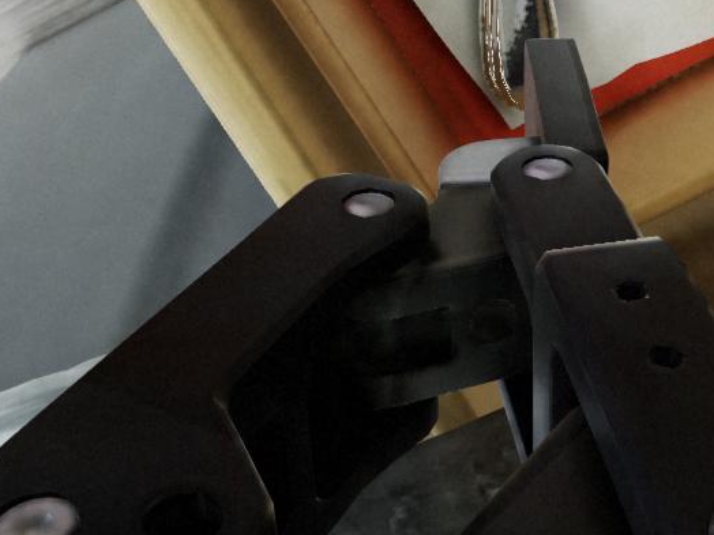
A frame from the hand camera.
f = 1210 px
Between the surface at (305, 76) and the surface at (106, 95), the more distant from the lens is the surface at (106, 95).
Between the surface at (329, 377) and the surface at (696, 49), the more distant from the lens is the surface at (696, 49).
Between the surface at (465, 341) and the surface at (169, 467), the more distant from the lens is the surface at (465, 341).
